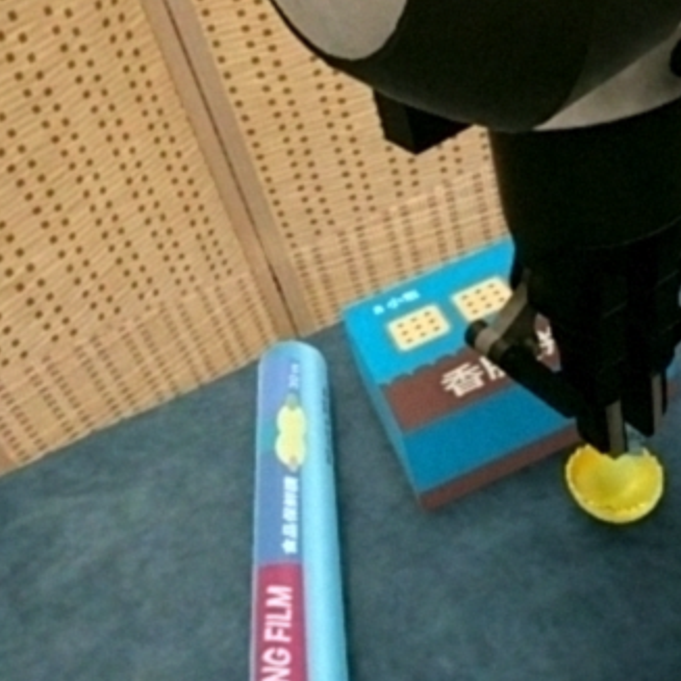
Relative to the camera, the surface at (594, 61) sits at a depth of 14 cm.
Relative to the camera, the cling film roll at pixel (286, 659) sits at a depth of 36 cm.
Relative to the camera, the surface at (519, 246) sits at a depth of 32 cm.
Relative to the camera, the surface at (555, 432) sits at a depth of 46 cm.
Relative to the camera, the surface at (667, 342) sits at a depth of 36 cm.
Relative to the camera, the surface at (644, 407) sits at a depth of 38 cm.
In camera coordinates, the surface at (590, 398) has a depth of 36 cm.
